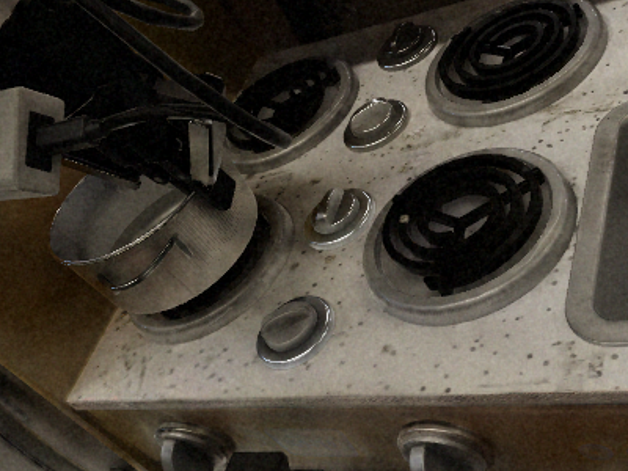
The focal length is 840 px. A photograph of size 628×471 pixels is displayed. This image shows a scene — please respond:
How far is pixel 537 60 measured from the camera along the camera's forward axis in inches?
22.05

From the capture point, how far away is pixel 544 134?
530 mm

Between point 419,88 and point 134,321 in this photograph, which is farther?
point 419,88

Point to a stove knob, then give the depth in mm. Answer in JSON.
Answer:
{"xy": [275, 325], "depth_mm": 507}

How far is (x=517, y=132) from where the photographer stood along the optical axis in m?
0.544

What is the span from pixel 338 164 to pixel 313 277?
4.42 inches

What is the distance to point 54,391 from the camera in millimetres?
585

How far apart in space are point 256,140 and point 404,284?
0.233 meters

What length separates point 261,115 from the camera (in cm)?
72.3

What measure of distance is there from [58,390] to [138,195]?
14.6 cm

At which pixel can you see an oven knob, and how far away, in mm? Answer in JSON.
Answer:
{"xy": [427, 459], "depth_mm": 450}

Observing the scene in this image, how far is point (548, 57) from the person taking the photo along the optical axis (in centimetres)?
56.3

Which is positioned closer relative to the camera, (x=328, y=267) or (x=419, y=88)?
(x=328, y=267)

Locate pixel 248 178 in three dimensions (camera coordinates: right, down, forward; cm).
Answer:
(-5.1, -4.5, 67.5)

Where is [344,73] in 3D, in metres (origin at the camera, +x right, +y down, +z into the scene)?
(0.026, -0.132, 0.691)

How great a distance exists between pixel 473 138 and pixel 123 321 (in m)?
0.285

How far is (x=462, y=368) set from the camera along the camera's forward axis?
433 millimetres

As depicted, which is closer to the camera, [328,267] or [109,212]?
[328,267]

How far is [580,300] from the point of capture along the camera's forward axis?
42.0 cm
